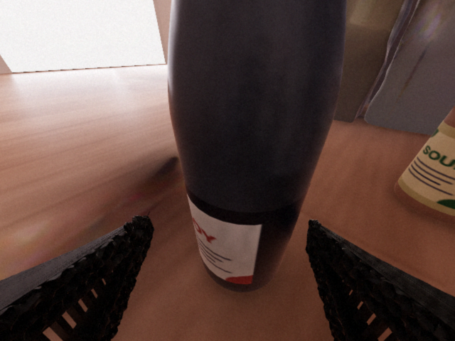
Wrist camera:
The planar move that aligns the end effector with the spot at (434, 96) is 34.2 centimeters to the right and 6.2 centimeters up.
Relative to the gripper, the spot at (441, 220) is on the right.
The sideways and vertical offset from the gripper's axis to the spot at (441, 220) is 19.3 centimeters to the right and 3.4 centimeters down.
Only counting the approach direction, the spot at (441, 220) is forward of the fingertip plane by 4.7 centimeters.
